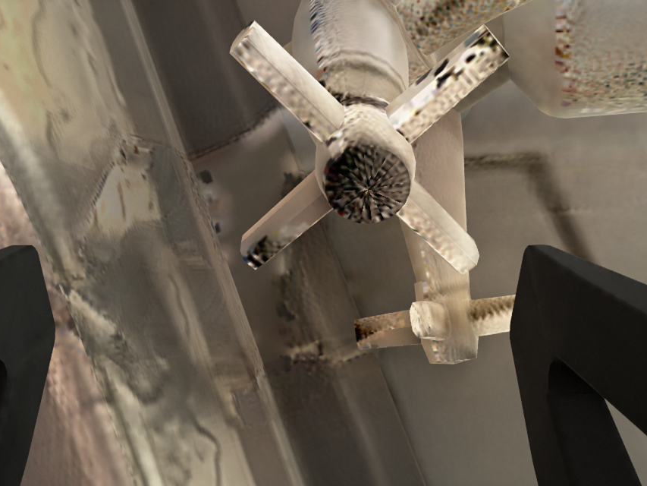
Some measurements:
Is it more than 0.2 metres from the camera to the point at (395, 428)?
yep

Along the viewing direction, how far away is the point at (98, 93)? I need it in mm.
232

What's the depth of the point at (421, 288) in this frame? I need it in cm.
20.3

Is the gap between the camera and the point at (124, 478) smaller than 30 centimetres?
yep

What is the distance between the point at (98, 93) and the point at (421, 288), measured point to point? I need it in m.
0.120

